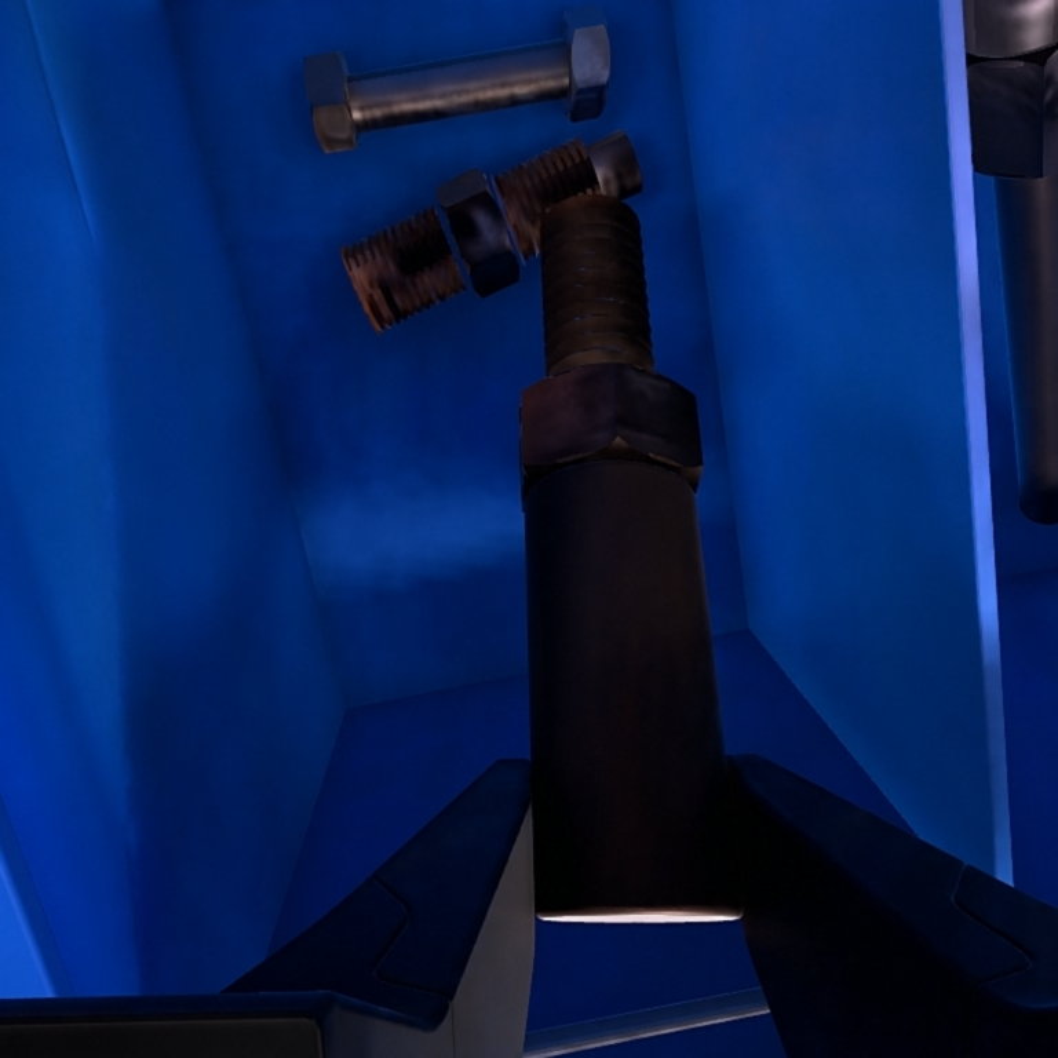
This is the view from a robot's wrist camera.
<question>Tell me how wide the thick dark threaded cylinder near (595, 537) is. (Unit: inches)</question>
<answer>0.9in</answer>
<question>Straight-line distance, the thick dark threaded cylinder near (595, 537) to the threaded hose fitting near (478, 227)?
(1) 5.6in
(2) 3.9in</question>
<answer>(2) 3.9in</answer>
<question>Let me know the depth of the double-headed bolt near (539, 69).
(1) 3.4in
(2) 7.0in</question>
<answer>(2) 7.0in</answer>
